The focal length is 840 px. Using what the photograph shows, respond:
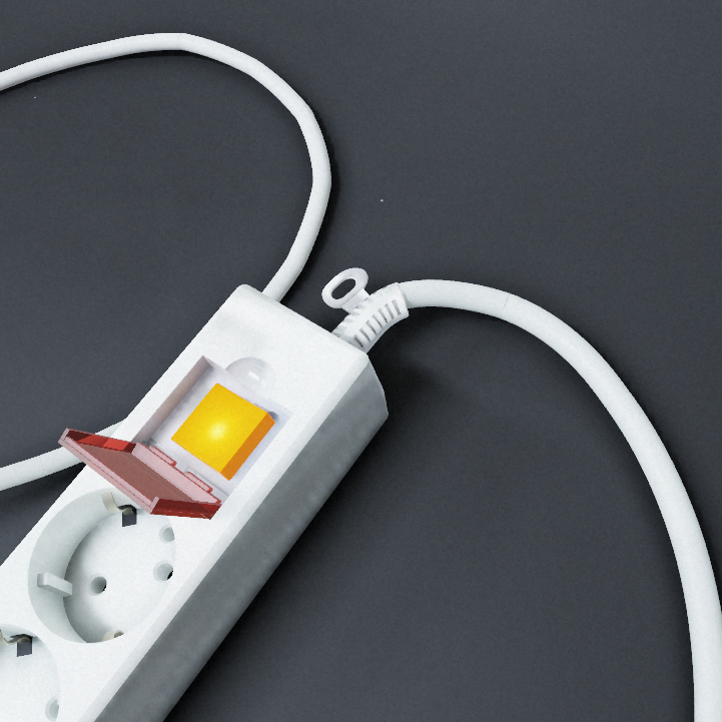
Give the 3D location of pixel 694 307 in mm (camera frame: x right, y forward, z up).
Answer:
(103, 259, 16)

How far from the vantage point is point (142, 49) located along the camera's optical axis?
349mm

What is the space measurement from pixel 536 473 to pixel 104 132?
0.22 metres

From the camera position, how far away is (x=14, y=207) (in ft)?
1.08

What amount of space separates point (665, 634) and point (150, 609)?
13.5 centimetres

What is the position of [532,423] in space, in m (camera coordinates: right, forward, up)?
(0.051, 0.251, -0.019)

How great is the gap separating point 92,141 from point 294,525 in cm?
18.9

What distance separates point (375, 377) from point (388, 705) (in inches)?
3.44

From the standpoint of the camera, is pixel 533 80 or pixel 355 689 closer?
pixel 355 689

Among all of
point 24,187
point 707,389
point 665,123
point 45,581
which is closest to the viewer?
point 45,581

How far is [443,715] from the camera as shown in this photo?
0.22 metres

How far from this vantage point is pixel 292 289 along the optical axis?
28.8 centimetres

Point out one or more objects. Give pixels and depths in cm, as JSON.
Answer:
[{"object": "white power strip cable", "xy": [431, 293], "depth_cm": 25.6}]

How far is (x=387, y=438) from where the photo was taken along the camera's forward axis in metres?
0.26

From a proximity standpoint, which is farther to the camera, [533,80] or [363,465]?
[533,80]

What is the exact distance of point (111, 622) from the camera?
0.22m

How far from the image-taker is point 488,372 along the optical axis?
26.1 cm

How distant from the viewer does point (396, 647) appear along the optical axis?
22.9 cm
